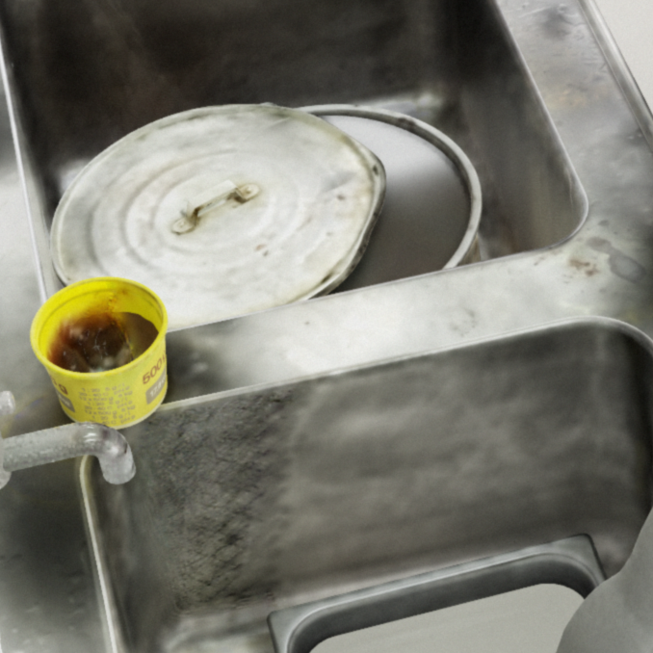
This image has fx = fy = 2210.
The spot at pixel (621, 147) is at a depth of 2.18 m.
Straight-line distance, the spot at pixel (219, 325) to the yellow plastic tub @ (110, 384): 0.17 m.
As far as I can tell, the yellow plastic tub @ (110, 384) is 1.92 m from the camera.
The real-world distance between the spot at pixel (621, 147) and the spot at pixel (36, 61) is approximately 0.75 m.
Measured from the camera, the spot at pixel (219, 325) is 2.05 m away.
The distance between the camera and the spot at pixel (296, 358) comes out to 2.01 m.
